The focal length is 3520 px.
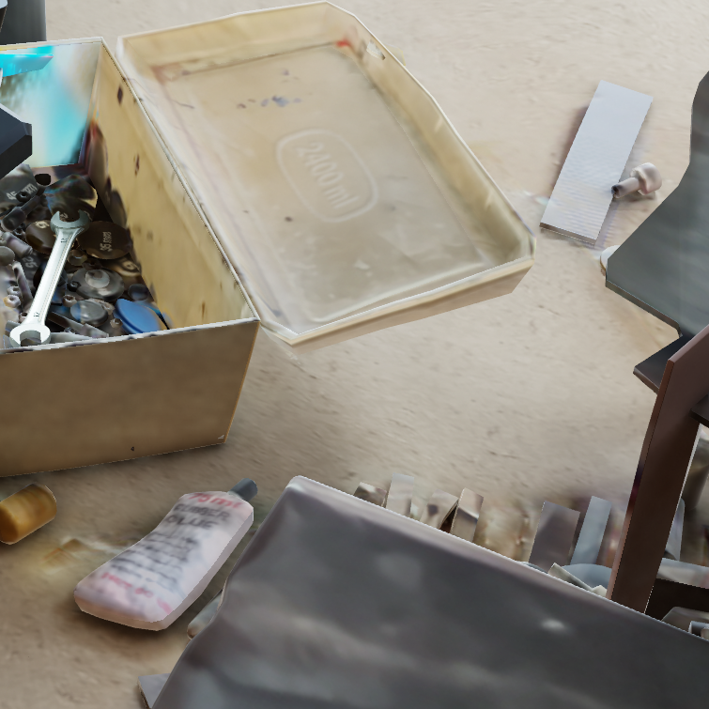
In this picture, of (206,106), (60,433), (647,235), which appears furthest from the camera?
(206,106)

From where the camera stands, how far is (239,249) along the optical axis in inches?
90.39

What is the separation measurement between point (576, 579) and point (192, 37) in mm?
498

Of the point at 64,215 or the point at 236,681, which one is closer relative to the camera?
the point at 236,681

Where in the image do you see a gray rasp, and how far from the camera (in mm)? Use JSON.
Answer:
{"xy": [585, 163], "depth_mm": 2586}

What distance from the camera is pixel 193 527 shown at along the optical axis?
7.141 ft

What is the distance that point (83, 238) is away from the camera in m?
2.395

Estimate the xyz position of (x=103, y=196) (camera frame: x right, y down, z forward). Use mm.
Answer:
(-174, -109, 2439)

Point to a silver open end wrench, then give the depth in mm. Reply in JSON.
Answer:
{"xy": [50, 274], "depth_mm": 2344}

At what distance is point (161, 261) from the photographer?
7.743 feet

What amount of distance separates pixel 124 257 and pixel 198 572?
31.9cm

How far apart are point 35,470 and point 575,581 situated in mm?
347

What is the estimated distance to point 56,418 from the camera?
219.7cm

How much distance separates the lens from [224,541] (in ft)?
7.134

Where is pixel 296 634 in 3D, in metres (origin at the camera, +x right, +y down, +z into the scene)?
(-0.029, 0.140, 1.760)

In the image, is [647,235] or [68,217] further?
[68,217]

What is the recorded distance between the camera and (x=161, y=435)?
88.50 inches

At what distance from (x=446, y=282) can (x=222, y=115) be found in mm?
237

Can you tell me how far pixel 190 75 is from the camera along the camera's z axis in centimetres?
242.9
